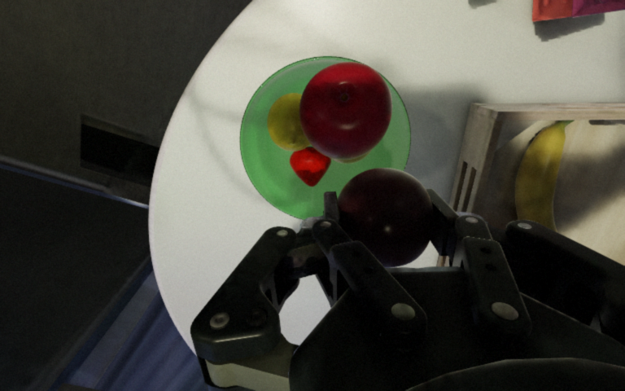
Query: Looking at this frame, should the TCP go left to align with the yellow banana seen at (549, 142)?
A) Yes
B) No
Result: B
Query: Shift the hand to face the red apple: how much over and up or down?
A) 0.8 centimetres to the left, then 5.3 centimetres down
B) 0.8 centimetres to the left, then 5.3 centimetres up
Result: B
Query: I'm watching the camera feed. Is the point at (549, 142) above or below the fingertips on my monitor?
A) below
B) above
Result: B
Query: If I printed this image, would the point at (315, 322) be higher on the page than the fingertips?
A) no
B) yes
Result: A
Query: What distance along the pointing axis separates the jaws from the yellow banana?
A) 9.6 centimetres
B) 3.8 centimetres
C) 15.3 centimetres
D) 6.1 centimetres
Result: C
